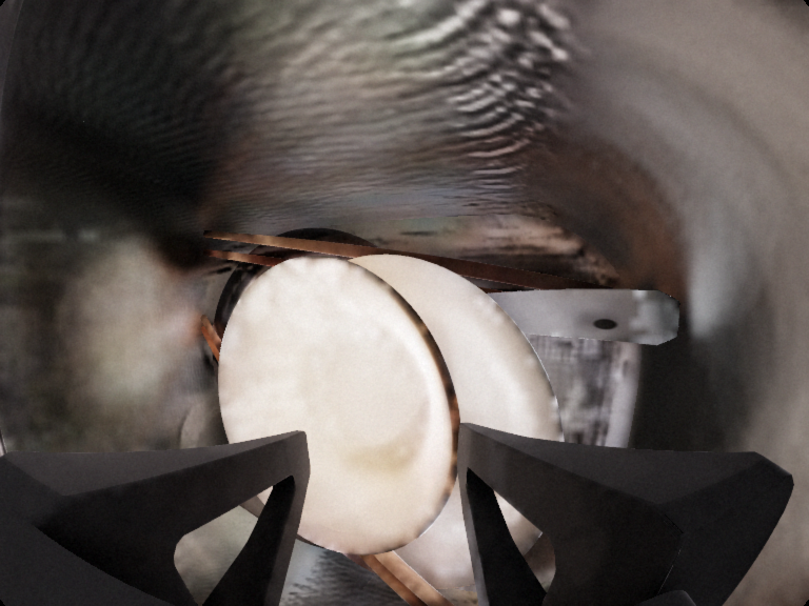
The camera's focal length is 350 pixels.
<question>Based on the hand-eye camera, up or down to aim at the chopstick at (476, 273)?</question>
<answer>Up from the camera's view.</answer>
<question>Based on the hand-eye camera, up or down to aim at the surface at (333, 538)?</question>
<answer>Down from the camera's view.</answer>
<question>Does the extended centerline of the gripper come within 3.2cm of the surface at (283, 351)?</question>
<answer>No.</answer>
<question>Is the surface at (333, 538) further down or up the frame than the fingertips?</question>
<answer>In the frame, the surface at (333, 538) appears further down.</answer>
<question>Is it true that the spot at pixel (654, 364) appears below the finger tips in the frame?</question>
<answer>No.</answer>
